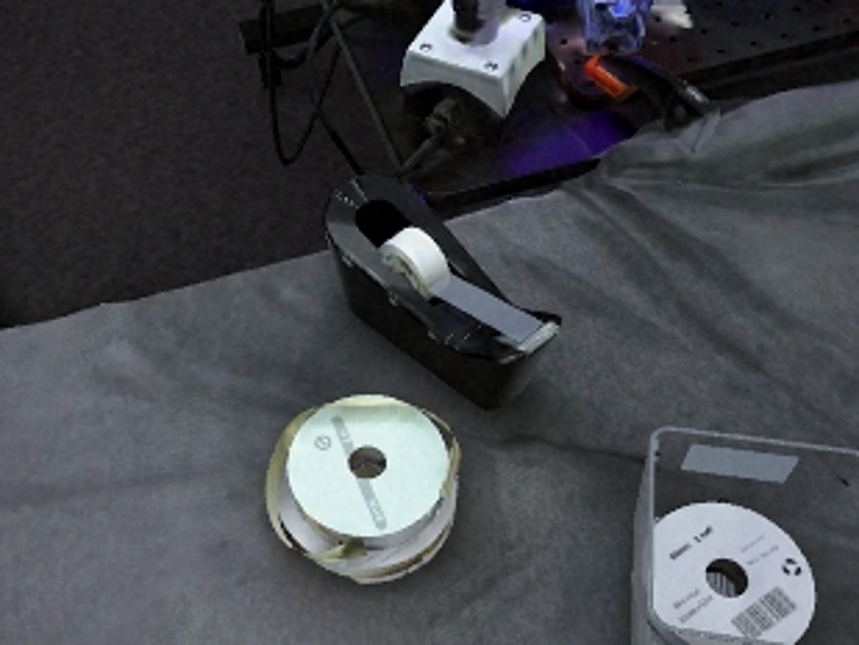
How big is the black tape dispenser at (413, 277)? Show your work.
Real size ≈ 15.8 cm
Edges: (327, 203), (530, 379)
Apparent size = √((530 - 327)² + (379 - 203)²) = 269 px
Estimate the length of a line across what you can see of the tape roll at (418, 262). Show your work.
Real size ≈ 3.5 cm
Edges: (393, 236), (437, 280)
Apparent size = √((437 - 393)² + (280 - 236)²) = 62 px
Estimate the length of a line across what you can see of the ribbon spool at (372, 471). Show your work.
Real size ≈ 10.4 cm
Edges: (267, 501), (458, 447)
Apparent size = √((458 - 267)² + (501 - 447)²) = 198 px
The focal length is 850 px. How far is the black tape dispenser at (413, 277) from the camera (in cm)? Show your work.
Depth = focal length · real size / apparent size = 850 · 15.8 / 269 = 49.9 cm
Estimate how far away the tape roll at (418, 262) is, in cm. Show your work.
Depth = focal length · real size / apparent size = 850 · 3.5 / 62 = 48.0 cm
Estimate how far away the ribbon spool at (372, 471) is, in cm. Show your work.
Depth = focal length · real size / apparent size = 850 · 10.4 / 198 = 44.6 cm
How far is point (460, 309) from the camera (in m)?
0.480
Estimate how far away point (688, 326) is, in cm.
52.0
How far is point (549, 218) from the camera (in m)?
0.571
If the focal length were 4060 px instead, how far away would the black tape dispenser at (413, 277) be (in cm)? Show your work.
Depth = focal length · real size / apparent size = 4060 · 15.8 / 269 = 238.5 cm
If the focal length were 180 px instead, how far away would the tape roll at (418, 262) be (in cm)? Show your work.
Depth = focal length · real size / apparent size = 180 · 3.5 / 62 = 10.2 cm
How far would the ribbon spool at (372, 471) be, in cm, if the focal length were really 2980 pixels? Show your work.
Depth = focal length · real size / apparent size = 2980 · 10.4 / 198 = 156.5 cm
